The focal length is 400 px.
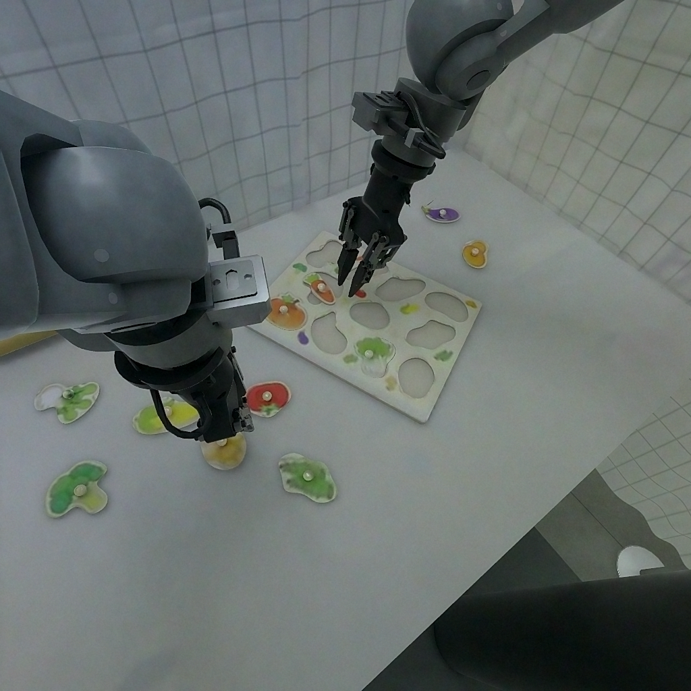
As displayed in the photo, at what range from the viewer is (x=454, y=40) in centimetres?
33.7

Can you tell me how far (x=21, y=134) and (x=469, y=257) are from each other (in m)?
0.640

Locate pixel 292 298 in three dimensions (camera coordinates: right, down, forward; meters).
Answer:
(-0.080, -0.071, 0.609)

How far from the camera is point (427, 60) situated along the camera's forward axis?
1.170ft

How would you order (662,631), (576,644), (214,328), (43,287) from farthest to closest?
1. (576,644)
2. (662,631)
3. (214,328)
4. (43,287)

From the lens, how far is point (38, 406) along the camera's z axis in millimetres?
490

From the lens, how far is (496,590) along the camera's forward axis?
851 mm

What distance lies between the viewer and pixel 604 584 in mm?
391

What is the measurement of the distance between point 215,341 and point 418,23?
1.067 ft

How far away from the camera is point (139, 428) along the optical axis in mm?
484

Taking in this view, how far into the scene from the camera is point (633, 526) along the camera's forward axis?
3.915ft

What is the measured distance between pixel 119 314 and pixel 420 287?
519 mm

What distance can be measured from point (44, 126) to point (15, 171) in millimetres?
29

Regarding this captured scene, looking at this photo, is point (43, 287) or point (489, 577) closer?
point (43, 287)

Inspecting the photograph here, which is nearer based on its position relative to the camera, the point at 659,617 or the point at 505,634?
the point at 659,617

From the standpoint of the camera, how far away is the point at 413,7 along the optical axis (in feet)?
1.162

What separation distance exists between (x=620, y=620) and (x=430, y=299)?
0.434m

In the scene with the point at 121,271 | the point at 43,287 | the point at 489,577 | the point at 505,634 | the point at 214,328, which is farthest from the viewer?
the point at 489,577

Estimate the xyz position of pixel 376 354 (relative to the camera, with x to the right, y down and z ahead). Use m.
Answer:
(0.044, 0.013, 0.564)

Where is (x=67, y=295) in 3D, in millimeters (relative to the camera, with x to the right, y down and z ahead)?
(-108, -20, 156)

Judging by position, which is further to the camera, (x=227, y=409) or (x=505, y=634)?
(x=505, y=634)

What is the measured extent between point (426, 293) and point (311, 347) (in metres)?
0.208

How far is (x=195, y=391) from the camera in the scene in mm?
302
